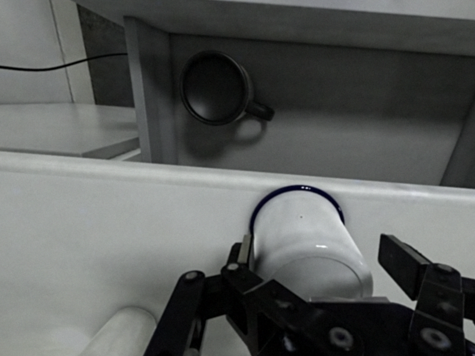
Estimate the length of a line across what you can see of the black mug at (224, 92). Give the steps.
Physical size: about 9.1 cm
Edges: (192, 116), (248, 75)
Size in pixels = sqrt((248 - 192)^2 + (116 - 75)^2) = 69 px
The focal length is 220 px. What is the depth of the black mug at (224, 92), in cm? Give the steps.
Depth = focal length * physical size / size in pixels = 220 * 9.1 / 69 = 29.0 cm
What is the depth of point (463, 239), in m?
0.216
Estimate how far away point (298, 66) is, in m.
0.337
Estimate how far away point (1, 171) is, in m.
0.202
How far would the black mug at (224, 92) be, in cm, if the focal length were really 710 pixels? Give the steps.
Depth = focal length * physical size / size in pixels = 710 * 9.1 / 69 = 93.6 cm
